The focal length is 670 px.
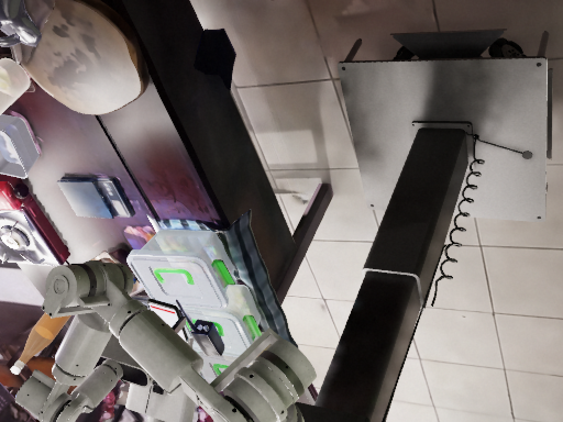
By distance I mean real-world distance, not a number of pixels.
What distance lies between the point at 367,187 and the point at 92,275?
131.3 cm

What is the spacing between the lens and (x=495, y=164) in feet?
6.462

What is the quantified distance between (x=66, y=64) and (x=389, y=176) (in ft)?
3.623

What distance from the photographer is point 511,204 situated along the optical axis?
2049mm

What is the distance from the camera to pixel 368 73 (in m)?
1.919

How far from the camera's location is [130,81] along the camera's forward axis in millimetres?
1392

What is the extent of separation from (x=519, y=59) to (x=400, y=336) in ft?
2.599

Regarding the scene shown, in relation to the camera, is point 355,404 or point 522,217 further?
point 522,217

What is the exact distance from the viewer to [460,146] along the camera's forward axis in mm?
1869

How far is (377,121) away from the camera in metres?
2.024

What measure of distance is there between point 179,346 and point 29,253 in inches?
46.76

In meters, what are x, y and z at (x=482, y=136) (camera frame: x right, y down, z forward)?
(0.576, -0.213, 1.922)

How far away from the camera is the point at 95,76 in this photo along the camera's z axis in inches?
55.92

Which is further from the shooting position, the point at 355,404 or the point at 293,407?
the point at 355,404

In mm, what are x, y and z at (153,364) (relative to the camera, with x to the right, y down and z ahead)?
(-191, 229, 1001)

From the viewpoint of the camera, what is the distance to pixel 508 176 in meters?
1.981

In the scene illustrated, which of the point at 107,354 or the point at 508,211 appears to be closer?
the point at 107,354

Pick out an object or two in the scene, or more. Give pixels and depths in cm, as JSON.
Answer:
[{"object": "round wooden cutting board", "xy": [105, 81], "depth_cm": 142.1}, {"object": "striped cloth", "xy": [247, 242], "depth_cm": 173.5}, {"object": "lidded plastic container", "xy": [165, 269], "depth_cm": 166.5}, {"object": "dark blue rectangular slab", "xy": [90, 193], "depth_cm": 173.9}, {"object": "clear plastic container", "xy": [209, 242], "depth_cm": 164.1}]
